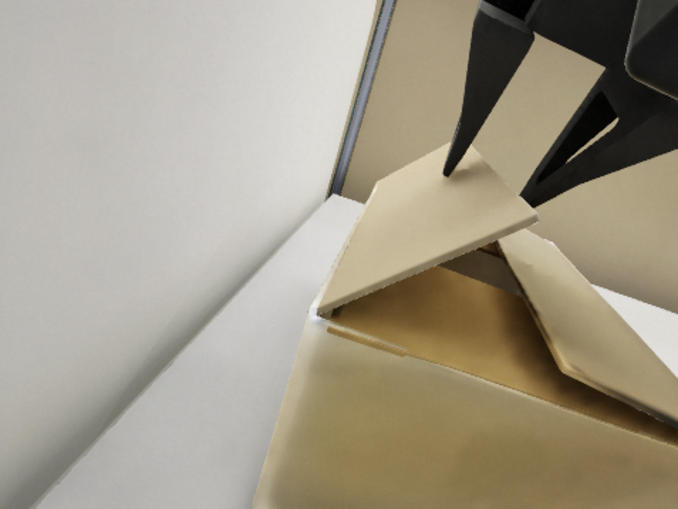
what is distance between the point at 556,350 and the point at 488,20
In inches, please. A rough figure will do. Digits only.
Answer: 4
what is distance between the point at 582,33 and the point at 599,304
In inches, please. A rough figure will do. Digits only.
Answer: 6
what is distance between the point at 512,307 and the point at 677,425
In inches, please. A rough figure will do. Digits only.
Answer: 3
